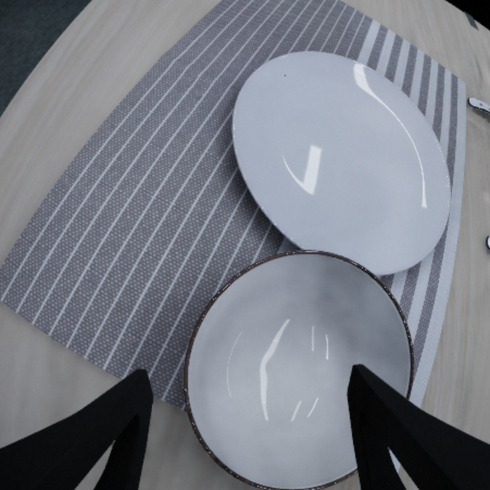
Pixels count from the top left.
**In the end effector's frame, what displacement reaches the white plate at pixel (x=316, y=145)?**
Right: 4.8 centimetres, up: 4.7 centimetres, forward: 18.8 centimetres.

**The gripper tips — how far from the white bowl at pixel (x=302, y=317)?**
11.1 centimetres.

**what depth is the spot at pixel (x=91, y=386) at**
17.1 centimetres.

**How far away along the pointing direction is the spot at pixel (x=485, y=378) from the gripper fingertips?**
10.4 centimetres.

**Does reaching the spot at pixel (x=91, y=386) mean moving the hand left or right?**
Left.

